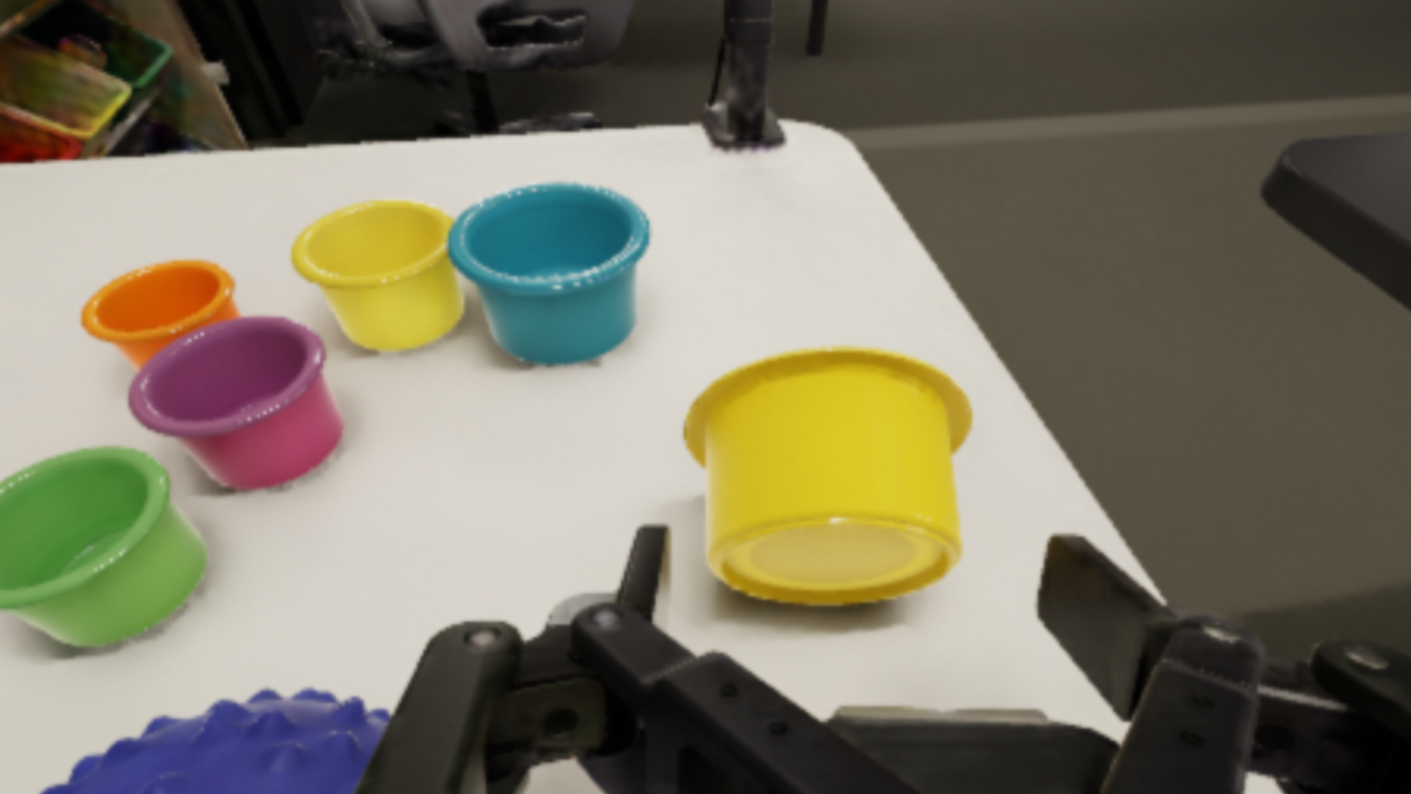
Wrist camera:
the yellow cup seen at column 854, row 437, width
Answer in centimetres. ~6.6cm.
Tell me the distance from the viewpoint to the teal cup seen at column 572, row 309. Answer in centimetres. ~27.0cm.
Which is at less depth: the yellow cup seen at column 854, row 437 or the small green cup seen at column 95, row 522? The yellow cup.
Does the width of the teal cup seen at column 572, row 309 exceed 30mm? Yes.
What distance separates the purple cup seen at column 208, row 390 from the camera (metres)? ~0.252m.
